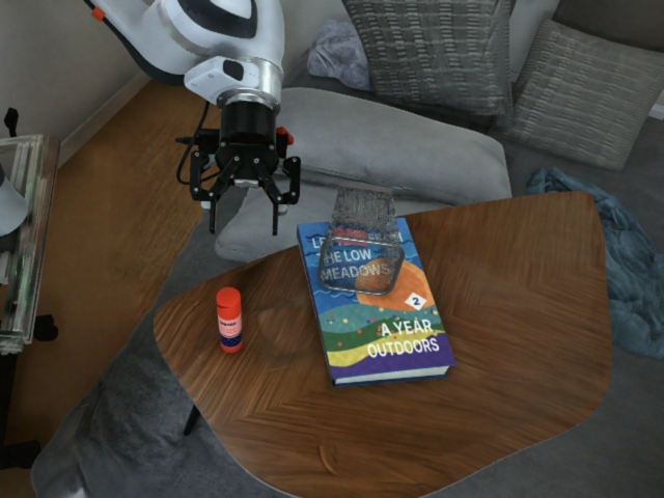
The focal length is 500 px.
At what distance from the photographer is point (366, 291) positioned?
669mm

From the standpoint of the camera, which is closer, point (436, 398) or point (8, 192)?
point (436, 398)

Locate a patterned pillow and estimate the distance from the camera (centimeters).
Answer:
[614,91], 171.6 centimeters

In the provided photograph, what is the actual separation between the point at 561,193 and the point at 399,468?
23.83 inches

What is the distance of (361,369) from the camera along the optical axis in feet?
2.00

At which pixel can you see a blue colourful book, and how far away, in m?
(397, 321), 0.651 m

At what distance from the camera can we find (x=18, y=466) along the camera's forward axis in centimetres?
130.0

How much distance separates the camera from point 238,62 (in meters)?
0.62

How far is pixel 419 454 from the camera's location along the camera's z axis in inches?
22.98

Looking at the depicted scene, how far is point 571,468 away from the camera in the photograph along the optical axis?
1.06m

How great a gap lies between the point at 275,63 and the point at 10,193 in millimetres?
606

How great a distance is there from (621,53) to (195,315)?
1.77 meters

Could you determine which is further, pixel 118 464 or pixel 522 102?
pixel 522 102

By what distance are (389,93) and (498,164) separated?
0.60 m

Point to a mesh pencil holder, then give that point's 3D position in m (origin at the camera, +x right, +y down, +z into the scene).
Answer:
(378, 197), at (0.064, -0.071, 0.693)

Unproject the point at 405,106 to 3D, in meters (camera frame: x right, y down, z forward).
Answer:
(0.277, -0.541, 1.890)

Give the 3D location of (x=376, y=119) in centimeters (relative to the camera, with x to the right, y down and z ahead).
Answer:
(11.8, -34.6, 133.6)

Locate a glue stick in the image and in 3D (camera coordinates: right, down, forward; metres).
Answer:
(229, 331), at (-0.122, 0.099, 0.597)

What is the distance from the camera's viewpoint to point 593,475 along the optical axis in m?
1.06

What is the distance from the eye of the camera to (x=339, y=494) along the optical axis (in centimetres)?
54.6

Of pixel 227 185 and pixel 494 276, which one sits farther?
pixel 494 276
